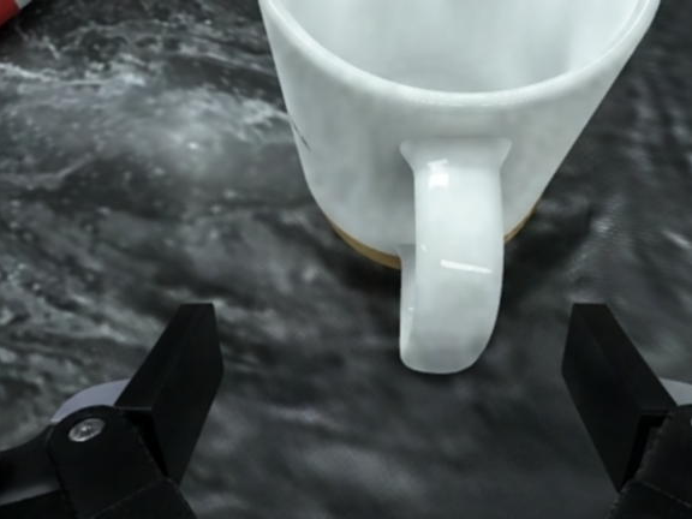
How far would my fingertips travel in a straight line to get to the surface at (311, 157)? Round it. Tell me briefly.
5 centimeters away.

